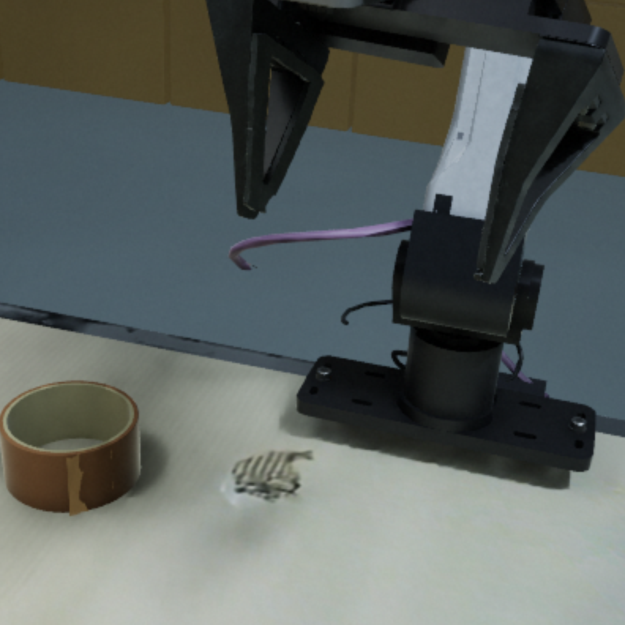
What is the distance between the camera and the brown tape roll at (49, 406)?
653 mm
Which lies at a shorter distance from the camera: the surface at (610, 120) or the surface at (490, 363)?
the surface at (610, 120)
From the camera's point of view, is the surface at (240, 130) or the surface at (477, 149) farther away?
the surface at (477, 149)
Guess how far the surface at (466, 259) is from the lens.
580 mm
Which is the more distant of the surface at (404, 267) and the surface at (576, 108)?
the surface at (404, 267)
